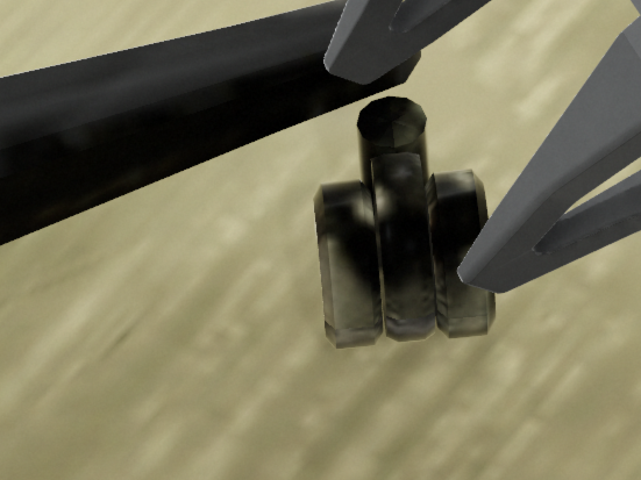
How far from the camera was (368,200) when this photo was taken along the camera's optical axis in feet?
5.712

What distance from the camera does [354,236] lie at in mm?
1730

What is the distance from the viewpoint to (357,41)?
1167mm

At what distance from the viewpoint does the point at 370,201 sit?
5.716 ft

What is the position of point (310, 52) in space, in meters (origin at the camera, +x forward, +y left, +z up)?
(1.735, 0.003, 0.058)

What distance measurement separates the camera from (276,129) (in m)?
1.741

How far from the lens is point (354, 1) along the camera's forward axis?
116.2 centimetres

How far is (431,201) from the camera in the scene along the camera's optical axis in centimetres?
173.9

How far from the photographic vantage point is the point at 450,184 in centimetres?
174.1

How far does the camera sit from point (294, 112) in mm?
1741
